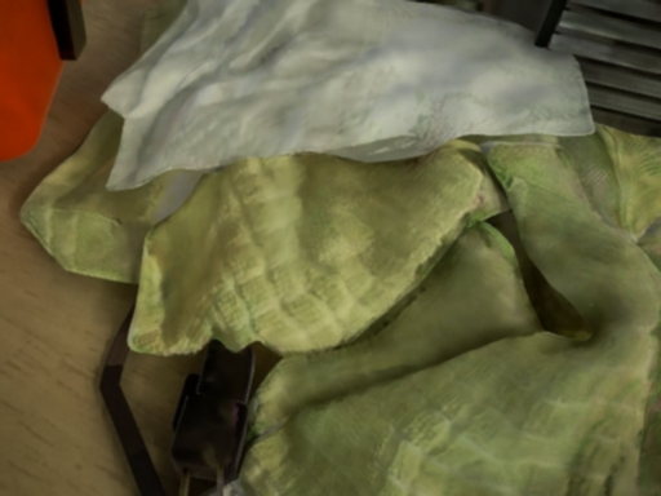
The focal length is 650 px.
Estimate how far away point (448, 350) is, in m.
0.180
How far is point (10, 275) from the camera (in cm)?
24.1
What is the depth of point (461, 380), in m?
0.163
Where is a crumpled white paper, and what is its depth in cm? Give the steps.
Pixel: (353, 72)
Edge pixels: (100, 101), (560, 50)
Span in pixels = √((560 - 100)² + (101 - 50)²) = 463 px
True span ≈ 16.4 cm
Distance = focal length · true span / span in pixels = 650 · 16.4 / 463 = 23.0 cm
